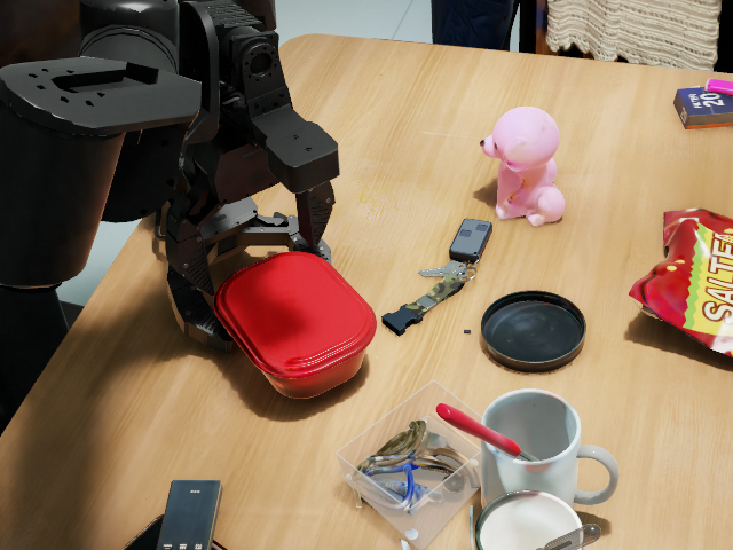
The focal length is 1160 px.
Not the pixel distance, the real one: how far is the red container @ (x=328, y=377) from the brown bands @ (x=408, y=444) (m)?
0.101 m
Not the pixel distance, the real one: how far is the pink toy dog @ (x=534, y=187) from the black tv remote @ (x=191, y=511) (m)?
0.507 m
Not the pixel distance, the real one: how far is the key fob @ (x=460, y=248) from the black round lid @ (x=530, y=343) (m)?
0.145 m
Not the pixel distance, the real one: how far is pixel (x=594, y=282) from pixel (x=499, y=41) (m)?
0.602 m
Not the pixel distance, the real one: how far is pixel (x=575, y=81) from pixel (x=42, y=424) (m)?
0.767 m
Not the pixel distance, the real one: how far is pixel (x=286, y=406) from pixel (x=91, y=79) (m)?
0.453 m
